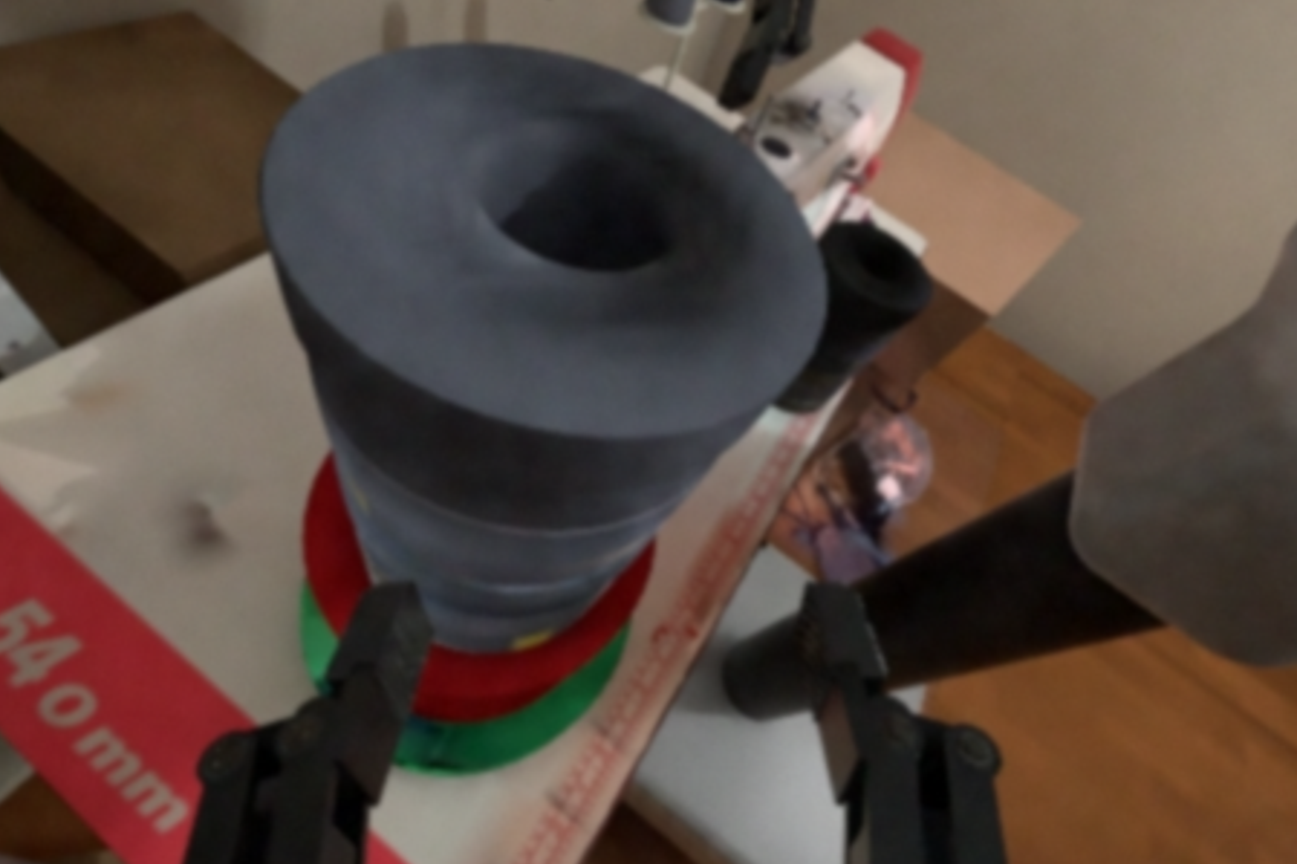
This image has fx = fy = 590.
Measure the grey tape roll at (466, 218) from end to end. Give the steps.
True span ≈ 14.5 cm
Edges: (479, 44), (637, 554)
Span in pixels = √((637 - 479)² + (554 - 44)²) = 534 px
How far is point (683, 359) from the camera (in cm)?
11.7
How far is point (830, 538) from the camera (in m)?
1.475
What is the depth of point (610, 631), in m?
0.280
